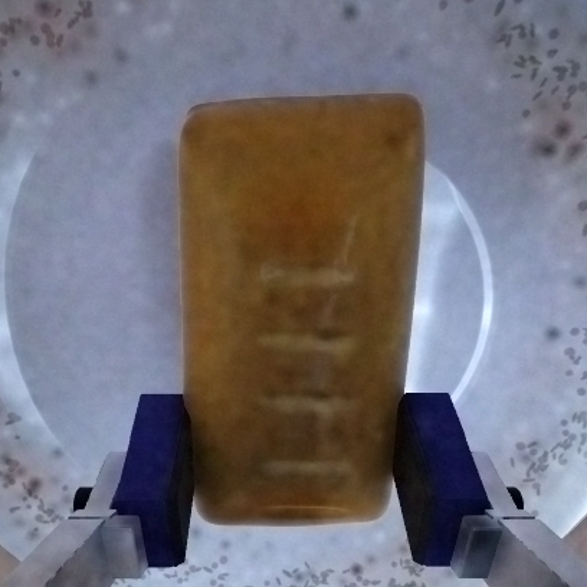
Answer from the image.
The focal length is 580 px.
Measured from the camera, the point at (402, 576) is 21.0 centimeters away.
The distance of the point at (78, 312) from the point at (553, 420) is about 16.4 centimeters.
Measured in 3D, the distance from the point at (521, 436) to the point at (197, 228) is 14.5 centimeters.
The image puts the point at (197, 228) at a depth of 11.3 centimeters.
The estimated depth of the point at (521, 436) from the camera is 20.2 centimeters.
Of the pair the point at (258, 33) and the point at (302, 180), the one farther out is the point at (258, 33).
